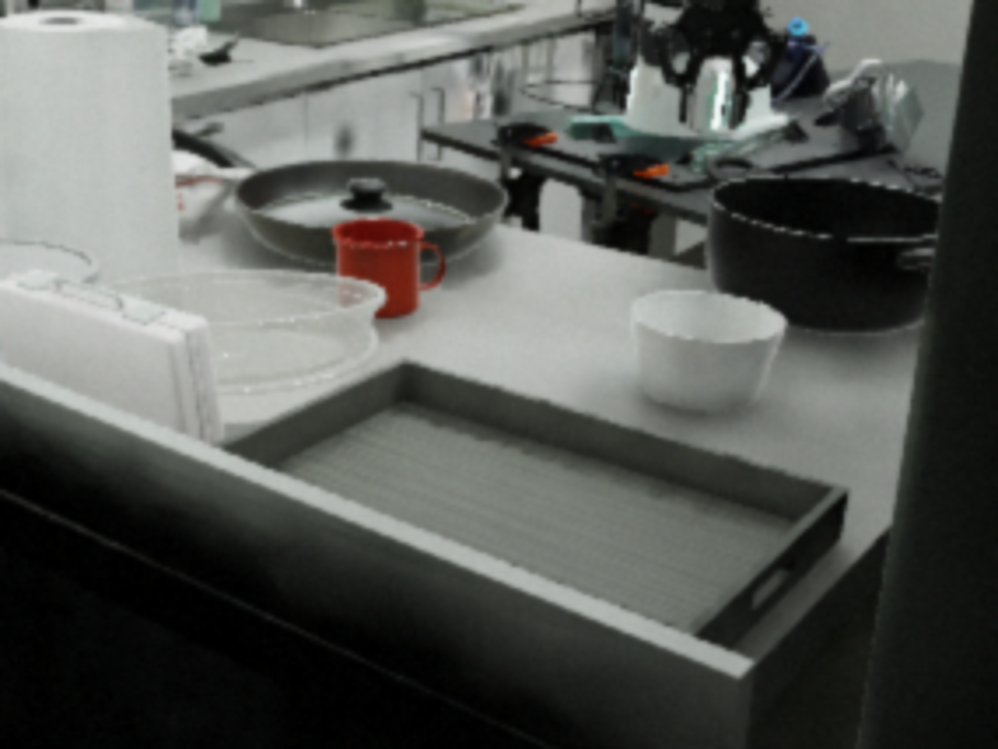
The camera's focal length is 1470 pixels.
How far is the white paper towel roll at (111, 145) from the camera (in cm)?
128.9
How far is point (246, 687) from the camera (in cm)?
122.6
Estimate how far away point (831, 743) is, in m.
1.071
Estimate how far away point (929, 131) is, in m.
2.128
